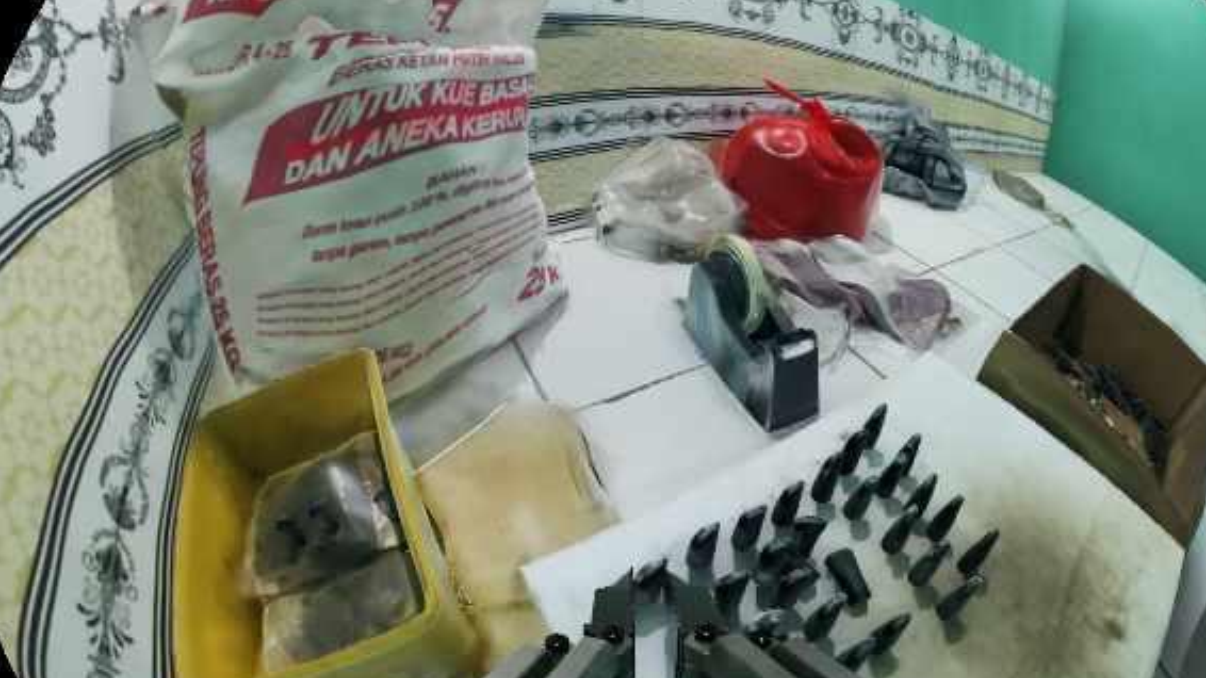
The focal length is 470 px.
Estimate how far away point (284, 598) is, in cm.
20.9
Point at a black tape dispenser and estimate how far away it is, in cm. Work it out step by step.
Pixel: (742, 354)
Edges: (697, 262), (812, 415)
Apparent span = √((812 - 697)² + (415 - 262)²) = 191 px
True span ≈ 17.5 cm
Distance from the camera = focal length × true span / apparent span = 470 × 17.5 / 191 = 43.1 cm
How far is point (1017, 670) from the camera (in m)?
0.12
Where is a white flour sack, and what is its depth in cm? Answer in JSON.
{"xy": [427, 62], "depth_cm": 24.6}
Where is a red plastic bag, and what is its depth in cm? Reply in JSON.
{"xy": [778, 154], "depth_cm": 59.2}
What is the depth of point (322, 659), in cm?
14.0
